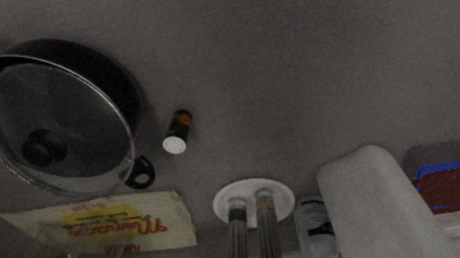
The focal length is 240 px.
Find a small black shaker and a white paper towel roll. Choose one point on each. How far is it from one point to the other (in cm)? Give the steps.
Small black shaker: pixel (182, 121), depth ~ 47.3 cm
White paper towel roll: pixel (366, 185), depth ~ 52.5 cm
Offset across the image ~ 40.5 cm
Depth offset = 52.5 - 47.3 = 5.2 cm
Distance = sqrt(offset across the image**2 + depth offset**2) = sqrt(40.5**2 + 5.2**2) = 40.8 cm
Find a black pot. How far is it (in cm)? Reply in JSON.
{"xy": [66, 52], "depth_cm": 35.9}
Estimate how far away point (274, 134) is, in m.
0.56
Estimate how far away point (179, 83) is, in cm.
47.1
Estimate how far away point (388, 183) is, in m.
0.50
